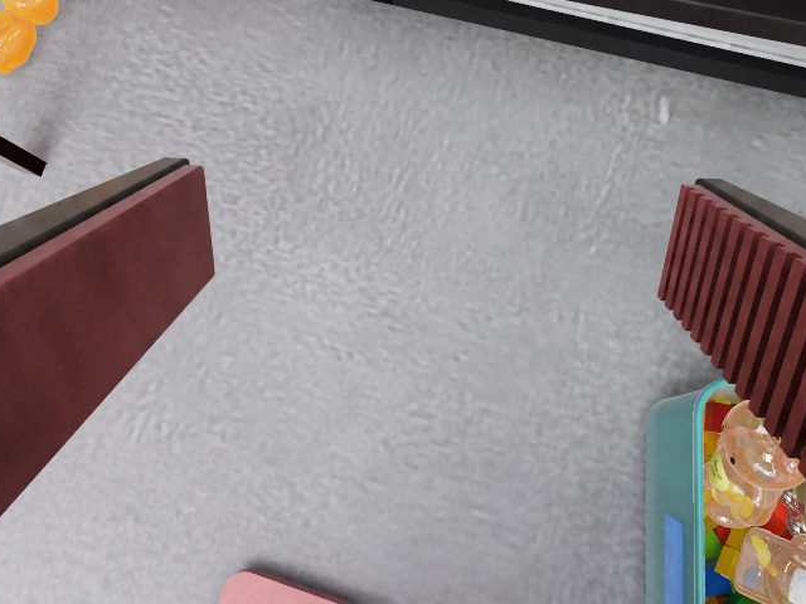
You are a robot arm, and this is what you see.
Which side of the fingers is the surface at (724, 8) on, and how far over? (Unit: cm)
right 12 centimetres
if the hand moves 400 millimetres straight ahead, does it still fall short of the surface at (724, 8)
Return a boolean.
false
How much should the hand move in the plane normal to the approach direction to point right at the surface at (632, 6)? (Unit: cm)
right 9 centimetres / up 4 centimetres
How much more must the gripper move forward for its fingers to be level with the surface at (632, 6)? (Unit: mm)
about 192 millimetres
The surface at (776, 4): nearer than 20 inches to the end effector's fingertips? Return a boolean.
true
